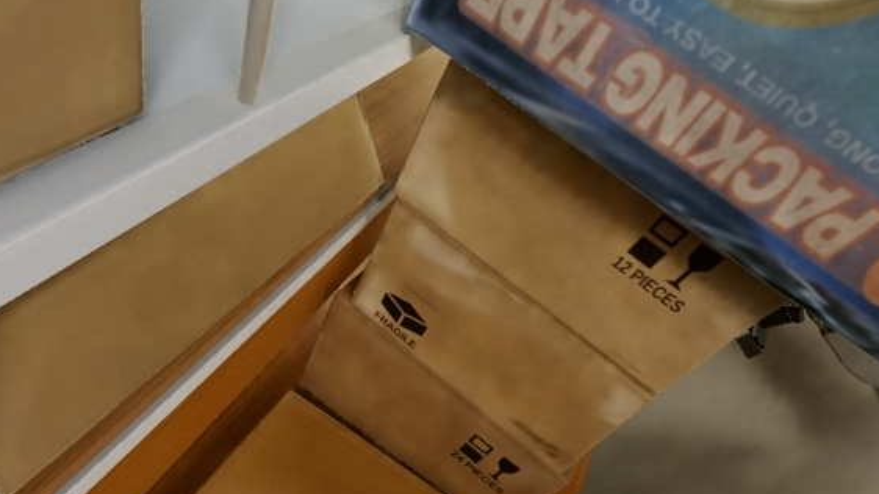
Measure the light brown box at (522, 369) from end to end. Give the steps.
Actual span ≈ 30.0 cm
Endpoints: (371, 253), (608, 434)
Apparent span = √((608 − 371)² + (434 − 253)²) = 298 px
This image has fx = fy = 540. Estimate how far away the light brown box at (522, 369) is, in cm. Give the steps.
Depth = focal length × actual span / apparent span = 540 × 30.0 / 298 = 54.4 cm
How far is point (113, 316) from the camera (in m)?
0.31
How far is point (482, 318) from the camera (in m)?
0.53
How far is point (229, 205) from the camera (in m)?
0.37
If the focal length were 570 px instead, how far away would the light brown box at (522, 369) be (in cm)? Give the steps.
Depth = focal length × actual span / apparent span = 570 × 30.0 / 298 = 57.4 cm
